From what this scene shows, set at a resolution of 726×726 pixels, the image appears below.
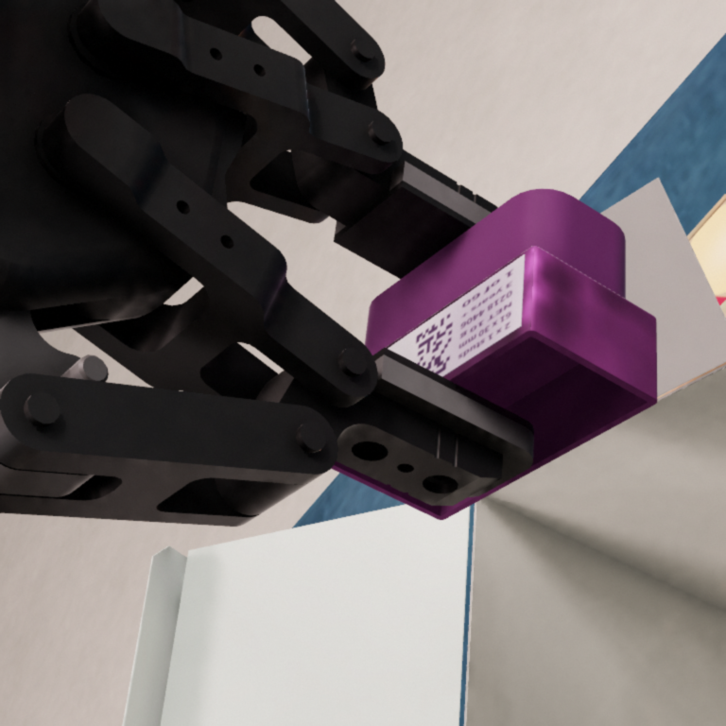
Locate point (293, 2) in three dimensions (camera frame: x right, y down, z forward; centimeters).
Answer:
(-1.3, -6.8, 29.9)

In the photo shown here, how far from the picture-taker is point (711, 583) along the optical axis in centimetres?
41.6

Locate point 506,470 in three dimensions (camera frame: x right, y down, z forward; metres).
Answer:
(0.026, 0.020, 0.293)

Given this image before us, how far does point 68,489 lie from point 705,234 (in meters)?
0.428

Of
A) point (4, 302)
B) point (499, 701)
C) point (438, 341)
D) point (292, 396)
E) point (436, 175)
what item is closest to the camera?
point (4, 302)

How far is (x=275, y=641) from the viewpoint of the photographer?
0.392 m

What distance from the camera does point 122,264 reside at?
248 millimetres

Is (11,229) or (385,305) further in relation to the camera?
(385,305)

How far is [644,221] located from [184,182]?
126 mm

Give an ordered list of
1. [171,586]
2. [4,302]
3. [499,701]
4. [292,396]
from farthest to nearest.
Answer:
1. [171,586]
2. [499,701]
3. [292,396]
4. [4,302]

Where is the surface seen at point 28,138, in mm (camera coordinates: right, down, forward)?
(-52, -35, 247)

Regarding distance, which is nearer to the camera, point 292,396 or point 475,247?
point 292,396

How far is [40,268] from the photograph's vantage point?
0.238 meters

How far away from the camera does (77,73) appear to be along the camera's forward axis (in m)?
0.259

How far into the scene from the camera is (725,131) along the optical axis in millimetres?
715

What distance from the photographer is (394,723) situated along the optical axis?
1.192 feet

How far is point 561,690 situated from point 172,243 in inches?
7.03

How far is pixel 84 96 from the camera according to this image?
24.6cm

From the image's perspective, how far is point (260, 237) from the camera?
260 millimetres

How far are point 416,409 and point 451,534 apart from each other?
113 millimetres

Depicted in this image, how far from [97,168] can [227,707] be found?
185mm

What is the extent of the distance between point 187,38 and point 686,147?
0.501m

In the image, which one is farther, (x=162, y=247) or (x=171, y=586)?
(x=171, y=586)
